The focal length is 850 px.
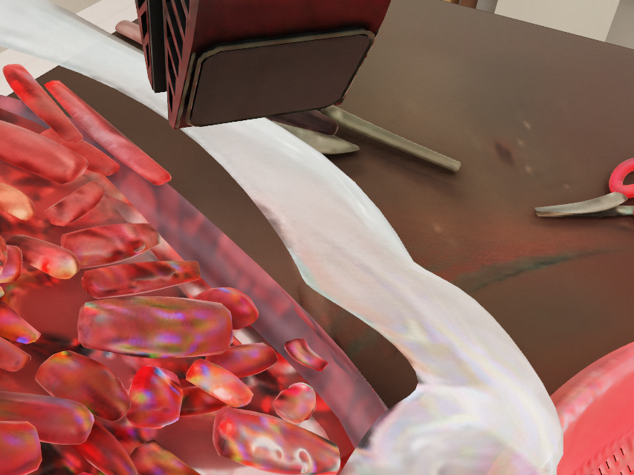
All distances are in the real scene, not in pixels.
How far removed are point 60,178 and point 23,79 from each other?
0.063 m

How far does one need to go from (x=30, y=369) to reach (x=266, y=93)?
5.95 inches

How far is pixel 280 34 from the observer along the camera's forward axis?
111 mm

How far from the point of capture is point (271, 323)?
271mm

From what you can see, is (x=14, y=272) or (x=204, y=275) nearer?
(x=14, y=272)

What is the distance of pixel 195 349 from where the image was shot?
0.232 m

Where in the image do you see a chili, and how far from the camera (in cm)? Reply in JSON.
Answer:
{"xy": [291, 457], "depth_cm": 22.1}

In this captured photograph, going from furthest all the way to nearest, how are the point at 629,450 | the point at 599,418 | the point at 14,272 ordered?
1. the point at 629,450
2. the point at 599,418
3. the point at 14,272

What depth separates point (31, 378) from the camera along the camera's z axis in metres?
0.239

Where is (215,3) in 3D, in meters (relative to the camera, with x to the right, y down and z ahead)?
(-0.012, -0.028, 0.101)

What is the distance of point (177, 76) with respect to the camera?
0.118 meters

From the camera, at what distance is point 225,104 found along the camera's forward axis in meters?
0.122

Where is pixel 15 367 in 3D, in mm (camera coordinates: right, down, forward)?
(-79, 34, 224)

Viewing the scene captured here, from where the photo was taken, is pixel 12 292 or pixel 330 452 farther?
pixel 12 292

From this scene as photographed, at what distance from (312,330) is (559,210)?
364 mm

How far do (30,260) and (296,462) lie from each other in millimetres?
104

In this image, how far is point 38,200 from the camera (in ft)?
0.960

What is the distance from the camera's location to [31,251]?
0.260 meters
